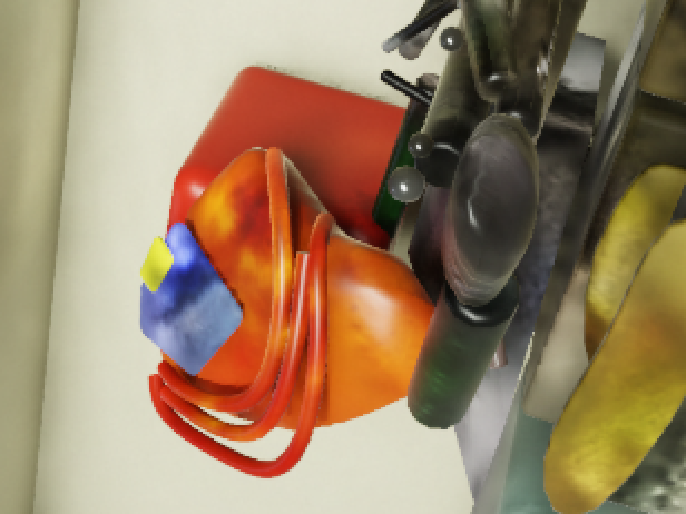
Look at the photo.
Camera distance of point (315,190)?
About 457 mm.
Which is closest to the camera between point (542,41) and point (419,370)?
Point (542,41).
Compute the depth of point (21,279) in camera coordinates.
About 549 mm.
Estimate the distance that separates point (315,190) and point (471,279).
About 182 mm.
